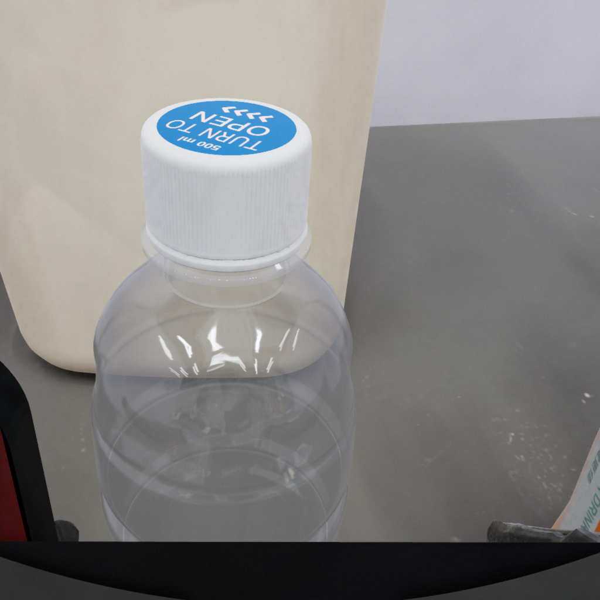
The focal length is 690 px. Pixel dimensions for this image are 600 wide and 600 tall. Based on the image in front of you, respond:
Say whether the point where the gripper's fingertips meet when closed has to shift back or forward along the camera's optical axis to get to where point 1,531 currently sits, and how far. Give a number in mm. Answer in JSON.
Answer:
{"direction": "back", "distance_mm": 110}

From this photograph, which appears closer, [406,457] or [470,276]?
[406,457]

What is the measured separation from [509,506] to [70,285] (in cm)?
22.6

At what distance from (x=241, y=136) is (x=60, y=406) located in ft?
0.90

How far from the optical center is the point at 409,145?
24.99 inches

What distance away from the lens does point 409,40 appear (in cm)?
62.6

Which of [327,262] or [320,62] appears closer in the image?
[320,62]

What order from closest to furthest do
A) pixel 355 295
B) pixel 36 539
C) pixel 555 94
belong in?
pixel 36 539 → pixel 355 295 → pixel 555 94

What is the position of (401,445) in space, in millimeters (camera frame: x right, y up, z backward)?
(50, -72, -341)

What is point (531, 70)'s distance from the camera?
0.67 m

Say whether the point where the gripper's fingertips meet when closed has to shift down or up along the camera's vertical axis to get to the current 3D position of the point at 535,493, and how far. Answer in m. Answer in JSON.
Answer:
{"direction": "down", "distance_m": 0.046}

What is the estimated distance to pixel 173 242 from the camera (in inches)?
4.77

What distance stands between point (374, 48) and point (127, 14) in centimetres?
9.8

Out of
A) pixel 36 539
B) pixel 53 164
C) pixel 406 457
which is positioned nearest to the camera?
pixel 36 539

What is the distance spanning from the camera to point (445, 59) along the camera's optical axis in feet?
2.11

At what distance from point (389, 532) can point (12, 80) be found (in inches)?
9.41

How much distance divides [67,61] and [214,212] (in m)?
0.17

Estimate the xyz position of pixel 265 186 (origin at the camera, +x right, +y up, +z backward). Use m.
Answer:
(-0.006, 0.019, -0.114)

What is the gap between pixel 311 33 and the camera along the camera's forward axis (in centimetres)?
25.2

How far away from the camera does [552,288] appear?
1.493ft

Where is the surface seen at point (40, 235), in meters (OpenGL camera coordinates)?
(-0.114, 0.029, -0.305)

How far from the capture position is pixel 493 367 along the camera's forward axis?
0.39m

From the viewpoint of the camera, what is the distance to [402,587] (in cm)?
1.9

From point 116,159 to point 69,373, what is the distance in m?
0.15

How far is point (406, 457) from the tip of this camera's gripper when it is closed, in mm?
204

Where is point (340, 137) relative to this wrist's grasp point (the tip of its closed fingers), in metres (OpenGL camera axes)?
(0.022, 0.111, -0.146)
